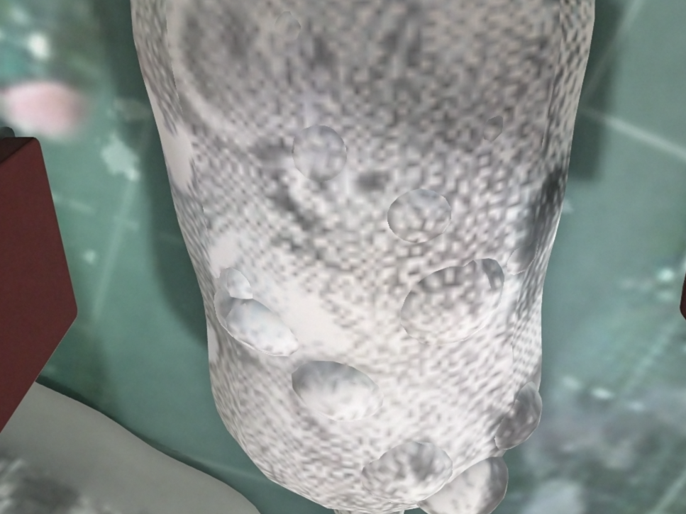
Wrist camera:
Input: After a 0.009 meters push forward along its pointing axis, is the end effector still shy of point x=613, y=50? (yes/no)
Output: Yes.
Input: How far should the hand move laterally to line up with point x=134, y=210 in m? Just the number. Count right as positive.
Output: -0.032
Input: if the hand moves 0.048 meters straight ahead, does it still fall short of point x=128, y=357
(yes/no)
Output: No.
Input: Is the gripper more to the left than point x=613, y=50 is? (yes/no)
Output: Yes.
Input: Tell me how much farther the gripper must advance to line up with point x=134, y=210. I need it in m. Just the number.
Output: 0.019
Input: Work out how far left or right point x=128, y=357 is from the claw. I need it in m. Just the number. Count right as positive.
Output: -0.037
